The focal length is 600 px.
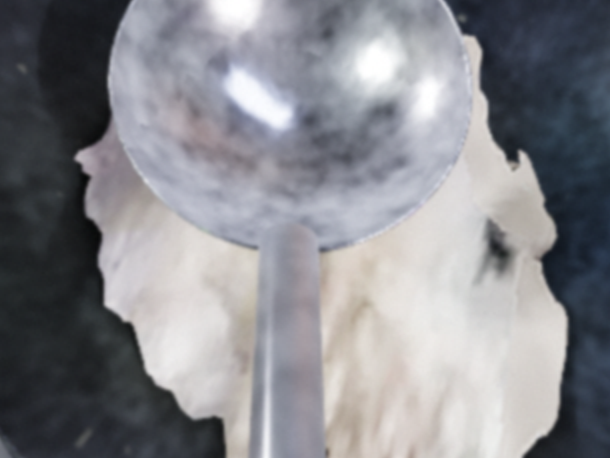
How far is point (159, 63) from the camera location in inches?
8.86

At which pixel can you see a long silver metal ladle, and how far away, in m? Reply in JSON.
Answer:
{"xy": [307, 33], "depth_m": 0.247}

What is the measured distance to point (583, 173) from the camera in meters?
0.312

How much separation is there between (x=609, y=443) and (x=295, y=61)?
20.4cm

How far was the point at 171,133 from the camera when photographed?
223mm

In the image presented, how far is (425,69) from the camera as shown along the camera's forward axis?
231mm

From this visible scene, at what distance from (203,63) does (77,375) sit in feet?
0.430

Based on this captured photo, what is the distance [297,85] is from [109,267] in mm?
111

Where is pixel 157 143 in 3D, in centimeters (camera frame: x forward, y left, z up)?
(21.5, 5.3, 3.0)

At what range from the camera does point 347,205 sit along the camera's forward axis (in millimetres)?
222

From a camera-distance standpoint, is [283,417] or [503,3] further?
[503,3]

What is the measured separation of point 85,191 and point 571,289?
0.772 feet

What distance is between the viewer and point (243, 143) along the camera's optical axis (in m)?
0.239

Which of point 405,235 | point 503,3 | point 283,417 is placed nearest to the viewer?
point 283,417

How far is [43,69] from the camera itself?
0.263m

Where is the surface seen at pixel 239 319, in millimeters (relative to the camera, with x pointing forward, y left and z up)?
(272, 31, -42)

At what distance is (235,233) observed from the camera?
200 mm

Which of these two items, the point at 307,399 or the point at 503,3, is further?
the point at 503,3
